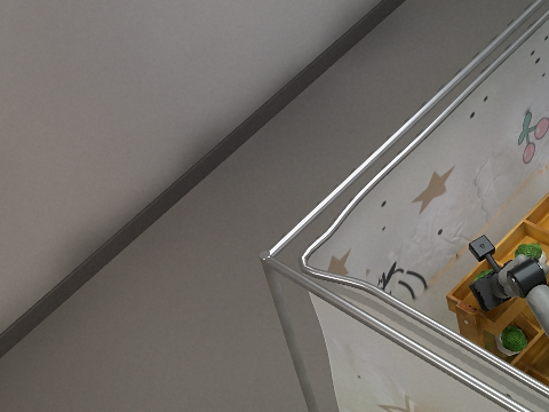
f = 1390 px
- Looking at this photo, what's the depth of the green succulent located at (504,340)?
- ~10.1 feet.
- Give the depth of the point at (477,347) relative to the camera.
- ~7.9 feet.
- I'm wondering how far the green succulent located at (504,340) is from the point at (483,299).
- ~0.7 feet.
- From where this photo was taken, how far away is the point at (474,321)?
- ~9.7 feet.
